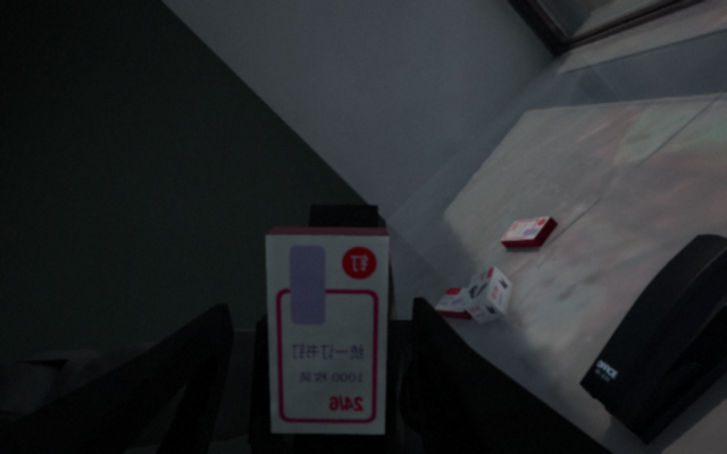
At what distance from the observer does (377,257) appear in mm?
125

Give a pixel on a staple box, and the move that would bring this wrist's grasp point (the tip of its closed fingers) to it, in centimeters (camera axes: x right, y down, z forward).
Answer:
(345, 349), offset (0.7, 1.2, 0.8)

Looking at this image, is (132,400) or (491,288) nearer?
(132,400)

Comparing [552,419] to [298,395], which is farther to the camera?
[298,395]

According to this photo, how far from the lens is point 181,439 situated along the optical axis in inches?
3.96

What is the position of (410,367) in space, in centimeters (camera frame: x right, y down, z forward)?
(2.4, 7.2, 21.0)

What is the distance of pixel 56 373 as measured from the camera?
487 mm

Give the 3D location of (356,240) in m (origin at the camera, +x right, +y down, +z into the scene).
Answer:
(-0.002, 0.004, 0.124)

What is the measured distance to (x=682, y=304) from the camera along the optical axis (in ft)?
0.750

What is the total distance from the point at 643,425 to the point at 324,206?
23.0 cm

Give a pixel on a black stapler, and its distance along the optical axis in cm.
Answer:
(642, 380), 23.3 cm

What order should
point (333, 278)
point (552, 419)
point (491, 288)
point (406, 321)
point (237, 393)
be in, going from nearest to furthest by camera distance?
point (552, 419) → point (333, 278) → point (406, 321) → point (237, 393) → point (491, 288)

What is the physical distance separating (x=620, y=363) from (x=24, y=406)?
58.6cm

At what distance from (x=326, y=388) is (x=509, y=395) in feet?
0.256

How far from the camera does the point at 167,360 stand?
3.38 inches

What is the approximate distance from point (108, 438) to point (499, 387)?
0.217 feet

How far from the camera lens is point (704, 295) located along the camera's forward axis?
0.228m

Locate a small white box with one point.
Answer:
[478, 301]

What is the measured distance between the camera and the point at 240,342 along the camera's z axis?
34.9 centimetres

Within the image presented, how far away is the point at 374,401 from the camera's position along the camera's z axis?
0.439ft
